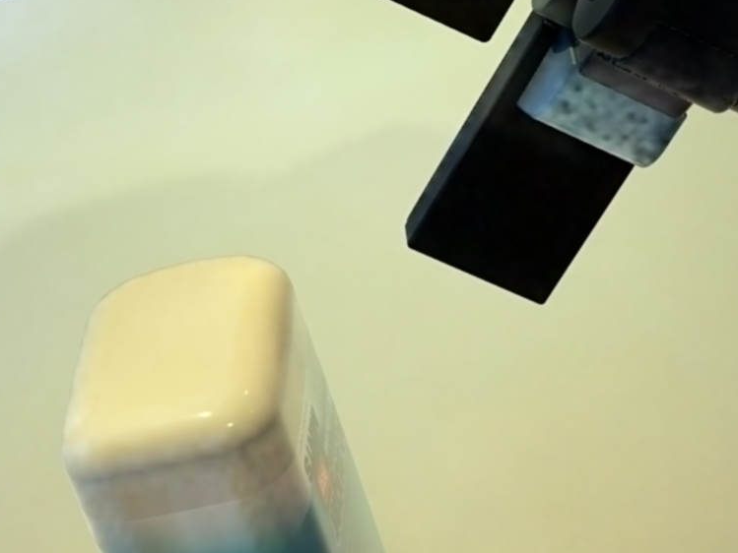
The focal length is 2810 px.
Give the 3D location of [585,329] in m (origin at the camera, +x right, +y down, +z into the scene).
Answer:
(0.049, 0.012, 0.631)

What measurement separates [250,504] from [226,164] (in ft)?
0.926

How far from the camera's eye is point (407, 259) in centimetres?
67.8

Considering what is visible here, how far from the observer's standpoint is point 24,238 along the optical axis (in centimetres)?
74.0

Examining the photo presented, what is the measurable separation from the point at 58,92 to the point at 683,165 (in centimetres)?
21.2

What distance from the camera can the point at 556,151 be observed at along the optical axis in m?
0.366

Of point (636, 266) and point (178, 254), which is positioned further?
point (178, 254)

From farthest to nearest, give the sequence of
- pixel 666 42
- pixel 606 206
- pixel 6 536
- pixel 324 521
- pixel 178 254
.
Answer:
pixel 178 254, pixel 6 536, pixel 324 521, pixel 606 206, pixel 666 42

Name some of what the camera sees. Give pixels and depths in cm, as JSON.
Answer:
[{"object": "blue mint box", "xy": [221, 551], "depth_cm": 47.6}]

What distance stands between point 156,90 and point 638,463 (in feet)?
0.841

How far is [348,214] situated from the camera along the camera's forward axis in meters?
0.704

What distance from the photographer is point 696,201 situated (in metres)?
0.664

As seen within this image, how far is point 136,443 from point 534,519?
13.4 centimetres

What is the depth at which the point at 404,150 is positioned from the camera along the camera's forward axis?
0.724 meters

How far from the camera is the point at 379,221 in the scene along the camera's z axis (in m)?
0.696

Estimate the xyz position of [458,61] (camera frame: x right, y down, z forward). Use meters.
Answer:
(0.024, -0.058, 0.757)

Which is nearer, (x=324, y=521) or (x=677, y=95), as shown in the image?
(x=677, y=95)

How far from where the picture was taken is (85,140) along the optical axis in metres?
0.779
